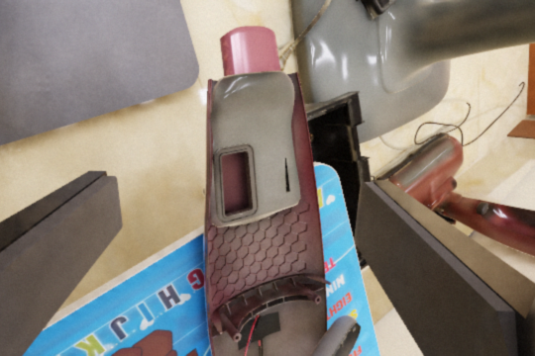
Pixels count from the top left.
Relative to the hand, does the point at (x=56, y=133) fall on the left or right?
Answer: It's left for the point at (x=56, y=133).
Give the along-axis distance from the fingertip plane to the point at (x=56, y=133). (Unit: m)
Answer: It's 0.325m.
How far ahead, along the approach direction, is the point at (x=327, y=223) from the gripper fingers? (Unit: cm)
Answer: 19.4cm from the fingertips.
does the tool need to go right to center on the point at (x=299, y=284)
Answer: Yes
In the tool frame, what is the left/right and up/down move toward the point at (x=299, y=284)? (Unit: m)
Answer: Go 0.050m to the right and 0.151m down.
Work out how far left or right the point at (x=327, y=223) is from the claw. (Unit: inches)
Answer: About 3.2in to the right, I think.
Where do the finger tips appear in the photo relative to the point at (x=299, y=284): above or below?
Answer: In the photo, the finger tips are above the point at (x=299, y=284).
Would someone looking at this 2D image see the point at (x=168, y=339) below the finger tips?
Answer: Yes.
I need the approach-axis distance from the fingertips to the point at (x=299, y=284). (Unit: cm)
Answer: About 15.7cm along the axis.
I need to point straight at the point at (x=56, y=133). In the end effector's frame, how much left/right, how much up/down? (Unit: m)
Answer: It's 0.248m to the left and 0.050m down.
